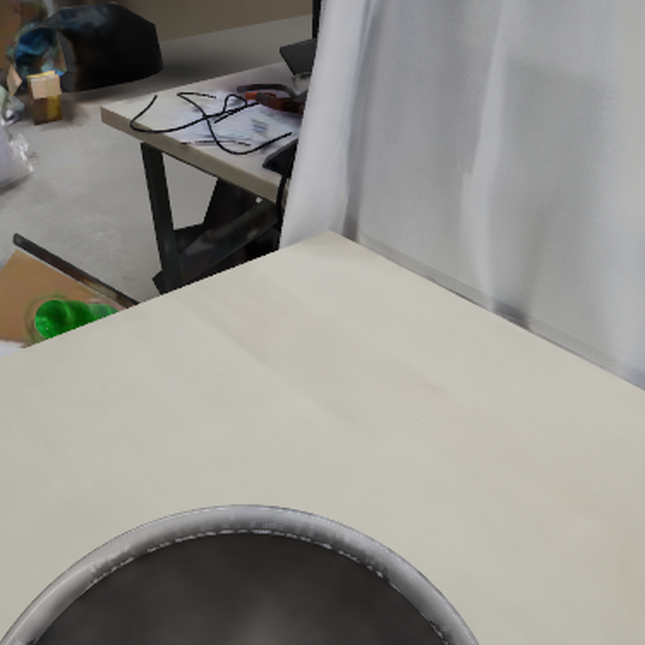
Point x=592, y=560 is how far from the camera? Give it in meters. 0.481
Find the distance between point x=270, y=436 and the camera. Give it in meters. 0.561
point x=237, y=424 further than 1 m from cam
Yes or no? no
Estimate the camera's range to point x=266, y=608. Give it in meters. 0.141
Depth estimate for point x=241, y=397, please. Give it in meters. 0.597
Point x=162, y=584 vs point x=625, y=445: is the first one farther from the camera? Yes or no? no
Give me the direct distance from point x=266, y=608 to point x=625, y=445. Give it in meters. 0.475
